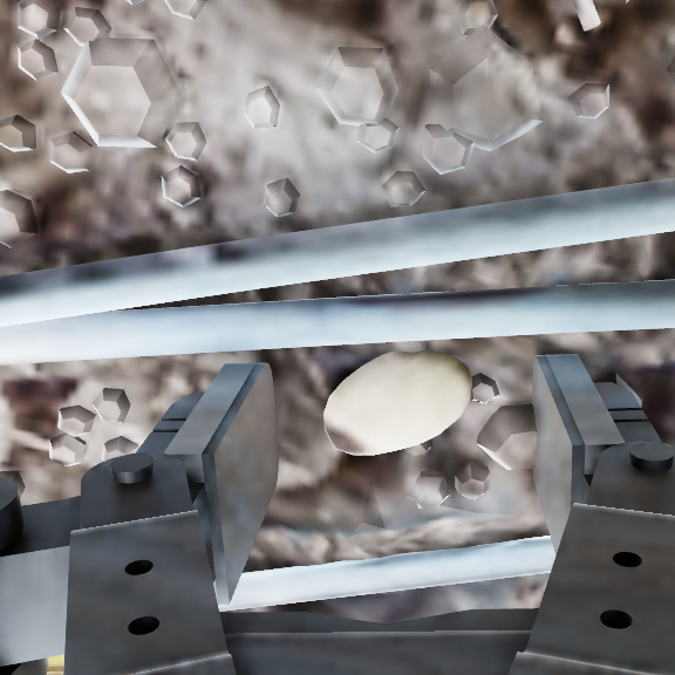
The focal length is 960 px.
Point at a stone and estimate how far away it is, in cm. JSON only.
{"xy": [400, 408], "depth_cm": 14.9}
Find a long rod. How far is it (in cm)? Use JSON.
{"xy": [136, 334], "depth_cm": 14.7}
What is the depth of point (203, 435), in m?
0.13
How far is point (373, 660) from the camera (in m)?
0.08
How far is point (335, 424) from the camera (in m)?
0.16
